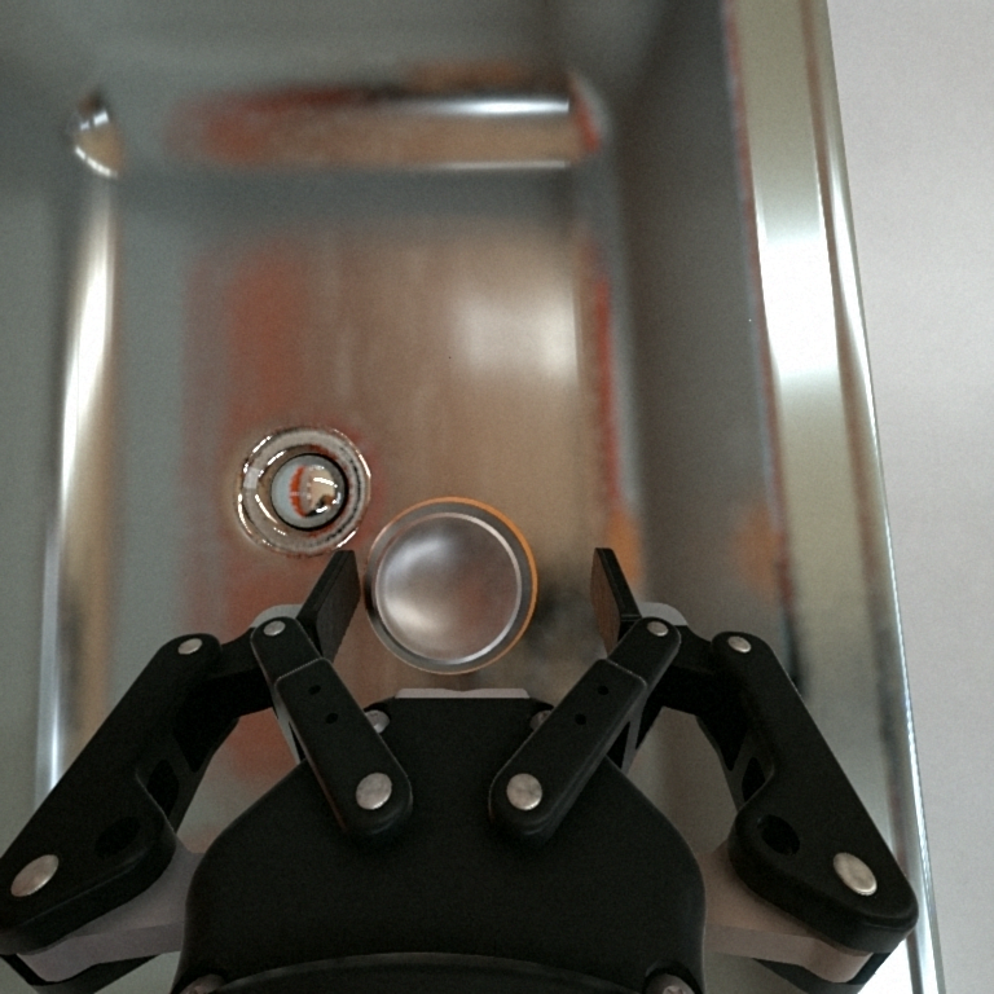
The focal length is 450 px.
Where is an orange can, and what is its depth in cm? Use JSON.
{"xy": [426, 576], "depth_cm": 14.1}
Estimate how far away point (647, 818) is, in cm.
7.8
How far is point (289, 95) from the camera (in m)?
0.238
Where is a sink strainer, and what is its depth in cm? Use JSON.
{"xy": [321, 487], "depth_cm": 24.1}
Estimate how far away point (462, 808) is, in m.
0.079
